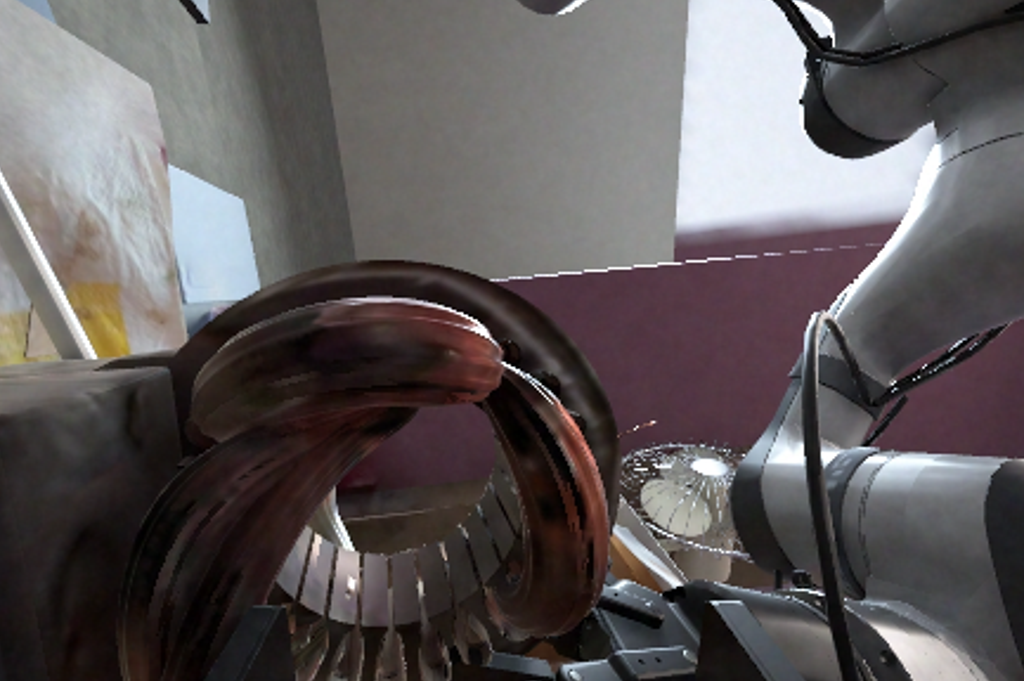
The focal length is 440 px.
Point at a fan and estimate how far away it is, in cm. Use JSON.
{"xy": [696, 514], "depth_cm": 97.4}
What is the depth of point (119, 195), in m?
0.313
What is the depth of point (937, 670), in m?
0.188
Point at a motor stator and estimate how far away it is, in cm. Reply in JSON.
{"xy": [367, 353], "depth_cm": 9.2}
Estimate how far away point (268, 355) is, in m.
0.093
